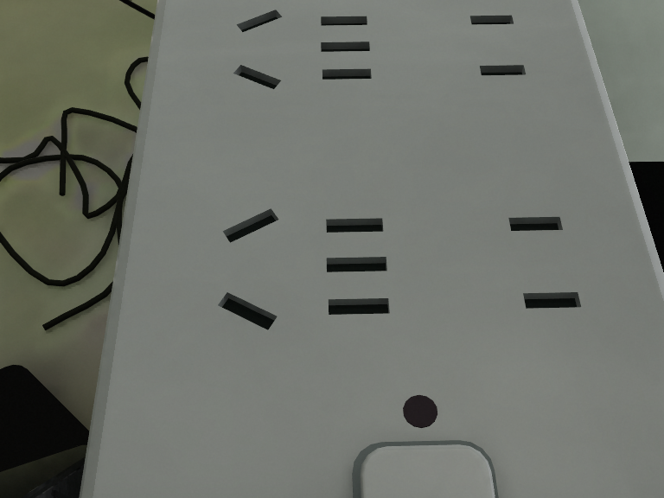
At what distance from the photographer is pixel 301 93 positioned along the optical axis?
0.12 m

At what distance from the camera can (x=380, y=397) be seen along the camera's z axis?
0.288 feet

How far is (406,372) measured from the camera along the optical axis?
0.09 meters

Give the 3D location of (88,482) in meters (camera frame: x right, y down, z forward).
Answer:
(-0.025, 0.024, 0.083)

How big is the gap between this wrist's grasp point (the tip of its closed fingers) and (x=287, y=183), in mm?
34

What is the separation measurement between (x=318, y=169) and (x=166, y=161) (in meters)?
0.02

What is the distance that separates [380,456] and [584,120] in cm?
5.8

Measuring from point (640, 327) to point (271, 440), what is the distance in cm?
4.5

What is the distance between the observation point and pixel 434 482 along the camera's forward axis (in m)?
0.08

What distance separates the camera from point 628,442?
0.09 m

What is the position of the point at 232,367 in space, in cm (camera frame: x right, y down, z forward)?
(-1.1, 1.3, 9.0)

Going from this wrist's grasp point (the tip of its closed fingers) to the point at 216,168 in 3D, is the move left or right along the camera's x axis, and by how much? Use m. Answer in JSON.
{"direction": "left", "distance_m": 0.023}

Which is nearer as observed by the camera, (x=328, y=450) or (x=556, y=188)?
(x=328, y=450)

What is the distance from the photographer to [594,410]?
0.285ft

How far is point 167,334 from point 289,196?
0.02 m

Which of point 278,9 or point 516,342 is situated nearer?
point 516,342

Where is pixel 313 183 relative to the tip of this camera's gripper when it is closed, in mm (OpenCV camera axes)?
(-10, -31, 1)

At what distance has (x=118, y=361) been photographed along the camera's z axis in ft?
0.30

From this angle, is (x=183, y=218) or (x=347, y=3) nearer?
(x=183, y=218)

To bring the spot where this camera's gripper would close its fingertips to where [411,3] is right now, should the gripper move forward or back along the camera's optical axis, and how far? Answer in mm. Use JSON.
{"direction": "forward", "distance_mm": 22}

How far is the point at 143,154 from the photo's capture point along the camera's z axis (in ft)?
0.35

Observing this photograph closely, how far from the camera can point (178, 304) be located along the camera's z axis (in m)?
0.09

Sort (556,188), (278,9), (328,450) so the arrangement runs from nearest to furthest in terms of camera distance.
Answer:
(328,450) → (556,188) → (278,9)

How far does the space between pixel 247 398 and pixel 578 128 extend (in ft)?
0.20

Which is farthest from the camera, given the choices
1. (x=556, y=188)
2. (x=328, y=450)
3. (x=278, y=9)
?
(x=278, y=9)

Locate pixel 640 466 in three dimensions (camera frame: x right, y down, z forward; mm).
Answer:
(32, 23, 83)
